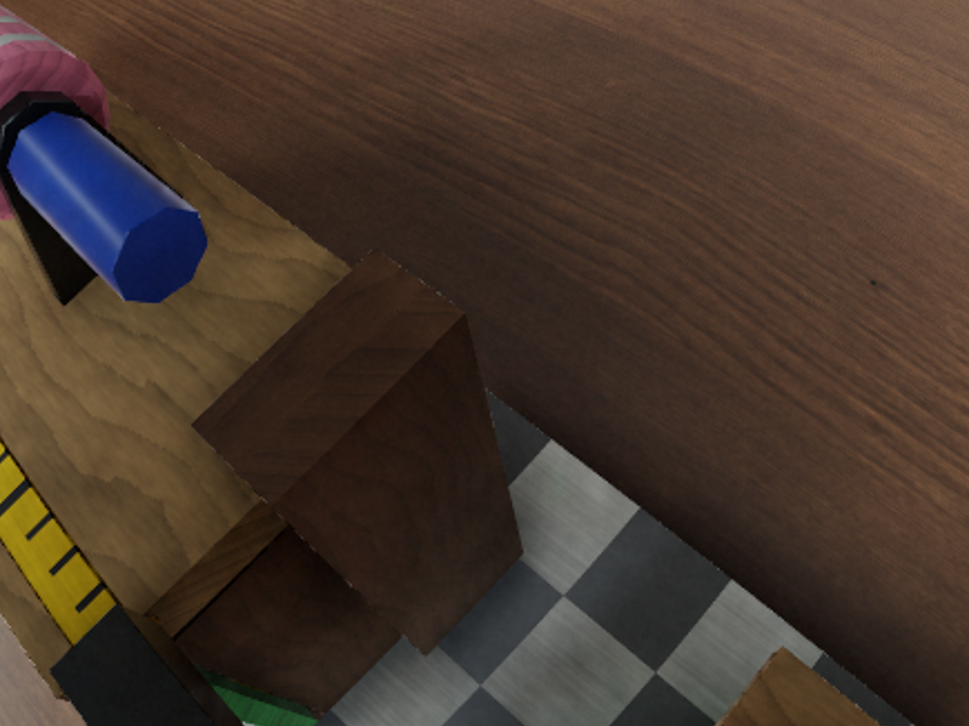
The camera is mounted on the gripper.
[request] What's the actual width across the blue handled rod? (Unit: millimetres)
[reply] 15 millimetres
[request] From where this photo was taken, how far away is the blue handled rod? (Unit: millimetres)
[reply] 107 millimetres
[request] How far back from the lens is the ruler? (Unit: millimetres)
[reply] 103 millimetres
